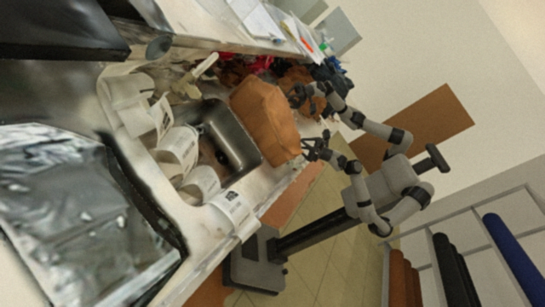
### How much farther away does the point at column 261, row 234 sit than the brown folded fabric seen at column 289, row 130 (m)?
0.944 m.

### what depth is the point at column 148, row 304 at
Use m.
0.500 m.

### the point at column 192, row 262 vs the point at column 266, row 232, which is further away
The point at column 266, row 232.

### At what distance from the camera does the point at column 172, row 158 appear (m)?
0.874 m.

